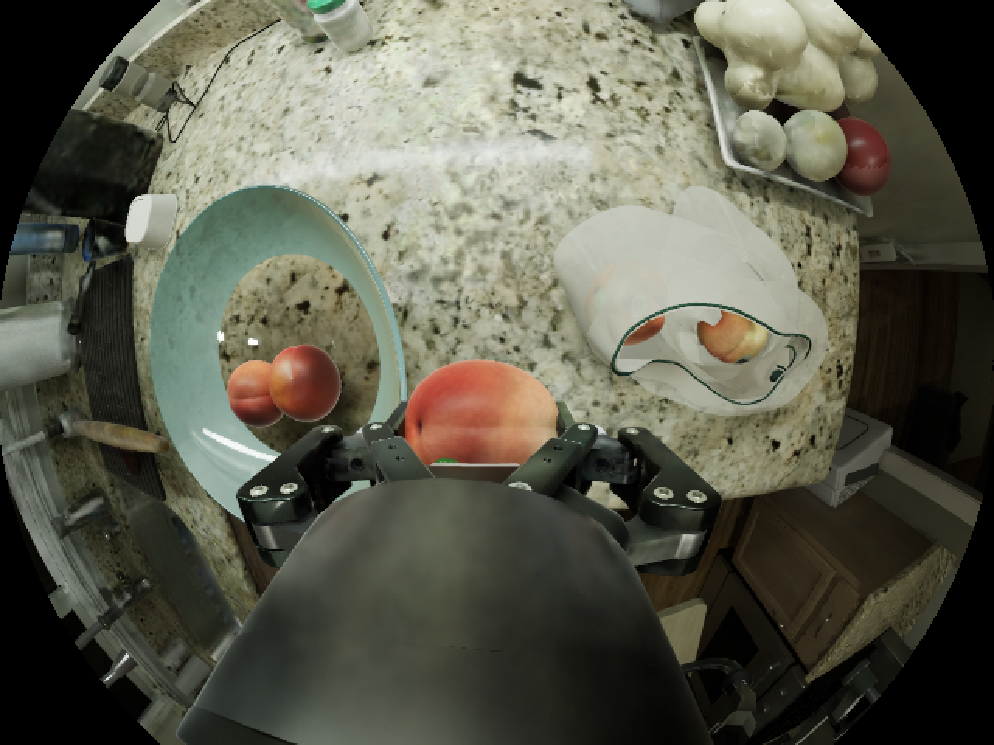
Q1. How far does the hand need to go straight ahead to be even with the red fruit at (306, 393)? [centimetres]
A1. Approx. 6.3 cm.

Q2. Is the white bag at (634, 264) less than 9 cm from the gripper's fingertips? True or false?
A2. False.

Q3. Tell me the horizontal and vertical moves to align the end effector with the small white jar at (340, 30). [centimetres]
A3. Move 15.2 cm to the left and 35.8 cm up to align with the small white jar at (340, 30).

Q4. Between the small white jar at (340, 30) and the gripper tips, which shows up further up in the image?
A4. In the image, the small white jar at (340, 30) appears further up.

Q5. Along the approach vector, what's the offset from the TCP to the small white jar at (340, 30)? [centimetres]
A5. 10.1 cm or so.

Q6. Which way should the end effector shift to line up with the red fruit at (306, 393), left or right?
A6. Left, judging by the image.

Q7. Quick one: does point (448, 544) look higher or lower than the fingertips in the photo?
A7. Point (448, 544) is lower in the photo.

